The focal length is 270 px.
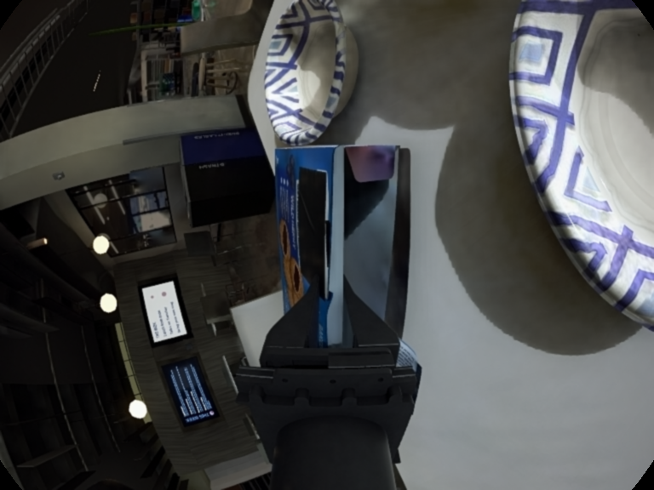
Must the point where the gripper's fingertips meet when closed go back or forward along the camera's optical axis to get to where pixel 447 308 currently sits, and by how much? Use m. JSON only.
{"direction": "back", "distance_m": 0.024}

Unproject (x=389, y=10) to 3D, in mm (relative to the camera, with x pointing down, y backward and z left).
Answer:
(-172, -141, -46)

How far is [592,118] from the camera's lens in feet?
0.224

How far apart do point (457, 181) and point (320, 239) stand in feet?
0.305

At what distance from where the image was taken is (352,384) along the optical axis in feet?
0.337

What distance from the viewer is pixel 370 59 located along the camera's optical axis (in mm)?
173

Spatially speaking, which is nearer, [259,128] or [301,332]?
[301,332]

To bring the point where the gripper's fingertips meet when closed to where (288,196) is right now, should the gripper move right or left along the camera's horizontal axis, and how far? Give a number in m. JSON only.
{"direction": "left", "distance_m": 0.036}

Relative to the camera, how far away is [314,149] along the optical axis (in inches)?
6.50

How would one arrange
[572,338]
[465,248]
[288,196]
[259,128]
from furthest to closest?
[259,128], [288,196], [465,248], [572,338]

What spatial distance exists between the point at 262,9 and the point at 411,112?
148.5 cm

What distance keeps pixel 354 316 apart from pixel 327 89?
20.3 cm

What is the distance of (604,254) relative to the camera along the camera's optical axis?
2.39 inches

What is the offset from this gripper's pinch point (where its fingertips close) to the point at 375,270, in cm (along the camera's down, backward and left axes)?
(-0.8, -0.3, -3.3)

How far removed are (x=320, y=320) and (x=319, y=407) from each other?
104mm

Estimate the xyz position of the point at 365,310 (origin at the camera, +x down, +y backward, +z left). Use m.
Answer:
(0.036, -0.145, -0.021)

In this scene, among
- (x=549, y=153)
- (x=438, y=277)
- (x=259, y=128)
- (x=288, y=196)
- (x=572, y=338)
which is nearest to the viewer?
(x=549, y=153)

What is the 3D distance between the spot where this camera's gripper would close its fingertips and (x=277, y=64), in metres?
0.235

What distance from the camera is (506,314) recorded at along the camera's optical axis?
13.0cm

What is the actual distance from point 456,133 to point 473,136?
1.1 cm

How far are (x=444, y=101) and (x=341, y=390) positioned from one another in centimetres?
16.5

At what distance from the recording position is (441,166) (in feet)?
0.496

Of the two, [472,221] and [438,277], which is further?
[438,277]

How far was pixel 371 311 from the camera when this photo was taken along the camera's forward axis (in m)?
0.144

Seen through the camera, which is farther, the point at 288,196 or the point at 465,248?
the point at 288,196

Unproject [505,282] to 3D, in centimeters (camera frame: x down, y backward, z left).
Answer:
(2.1, -12.9, -10.1)

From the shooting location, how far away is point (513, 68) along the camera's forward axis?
0.231ft
